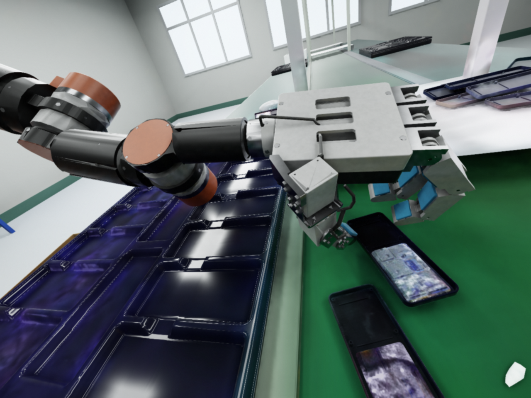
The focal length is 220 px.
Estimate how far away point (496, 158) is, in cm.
36.8
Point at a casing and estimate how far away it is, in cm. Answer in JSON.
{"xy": [521, 99], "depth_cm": 39.3}
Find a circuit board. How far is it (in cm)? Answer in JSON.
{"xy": [400, 270], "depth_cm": 23.0}
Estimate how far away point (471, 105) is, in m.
0.43
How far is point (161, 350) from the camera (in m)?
0.21
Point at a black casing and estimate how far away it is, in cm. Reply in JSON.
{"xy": [376, 226], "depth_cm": 29.0}
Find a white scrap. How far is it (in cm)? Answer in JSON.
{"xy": [513, 377], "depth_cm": 16.0}
